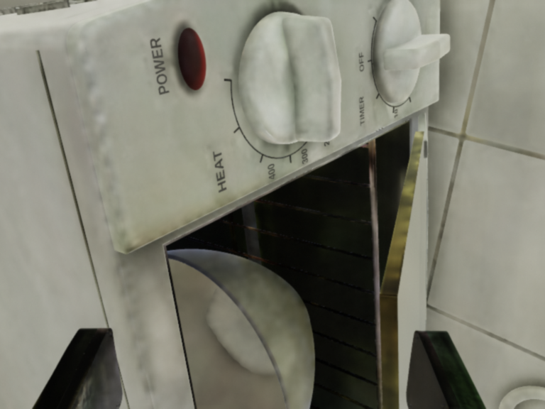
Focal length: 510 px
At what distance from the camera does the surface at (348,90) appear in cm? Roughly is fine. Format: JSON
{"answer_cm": 19}

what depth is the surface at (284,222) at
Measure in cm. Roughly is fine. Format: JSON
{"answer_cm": 31}

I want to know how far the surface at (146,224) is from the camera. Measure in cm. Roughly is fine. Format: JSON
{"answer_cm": 13}

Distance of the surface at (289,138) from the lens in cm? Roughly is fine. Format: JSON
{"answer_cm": 16}

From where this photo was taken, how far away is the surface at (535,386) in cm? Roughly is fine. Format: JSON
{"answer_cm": 29}

